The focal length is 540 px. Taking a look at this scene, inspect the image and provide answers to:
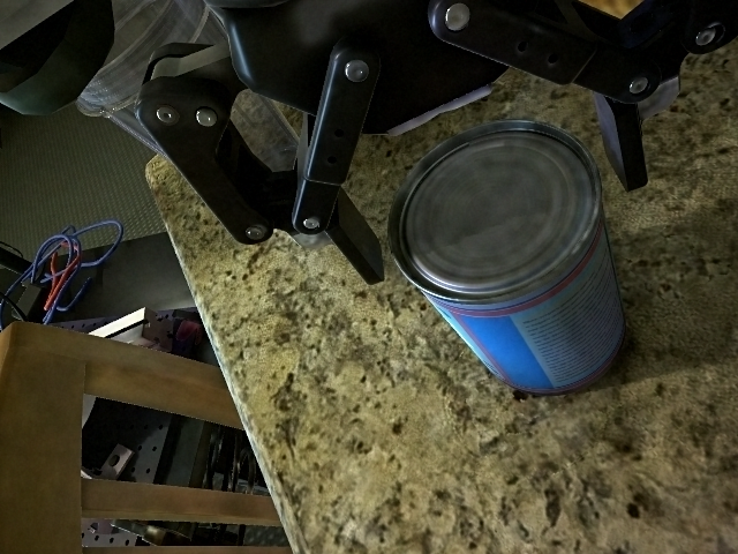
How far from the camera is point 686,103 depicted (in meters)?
0.30

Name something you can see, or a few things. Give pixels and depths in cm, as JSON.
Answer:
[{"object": "blue can", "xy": [536, 259], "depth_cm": 17.0}]

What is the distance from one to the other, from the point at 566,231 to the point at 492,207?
0.03 m

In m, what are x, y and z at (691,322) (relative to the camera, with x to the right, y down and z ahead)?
(0.146, 0.021, 0.245)

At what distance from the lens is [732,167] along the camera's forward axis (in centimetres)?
26.8

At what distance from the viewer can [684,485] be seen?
218mm

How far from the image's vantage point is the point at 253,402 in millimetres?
338

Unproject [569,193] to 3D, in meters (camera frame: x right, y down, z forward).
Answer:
(0.065, -0.027, 0.176)

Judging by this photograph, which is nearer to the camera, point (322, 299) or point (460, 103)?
point (460, 103)

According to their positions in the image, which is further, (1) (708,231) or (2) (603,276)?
(1) (708,231)

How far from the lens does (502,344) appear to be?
20.3cm

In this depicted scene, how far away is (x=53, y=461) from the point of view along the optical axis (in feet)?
1.15

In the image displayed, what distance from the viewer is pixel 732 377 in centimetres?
22.8

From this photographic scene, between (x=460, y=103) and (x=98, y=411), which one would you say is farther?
(x=98, y=411)

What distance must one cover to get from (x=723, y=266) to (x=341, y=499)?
0.22m

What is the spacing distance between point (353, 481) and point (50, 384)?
0.23 meters

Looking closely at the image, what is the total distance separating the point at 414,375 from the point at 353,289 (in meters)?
0.07

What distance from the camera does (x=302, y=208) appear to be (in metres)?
0.17
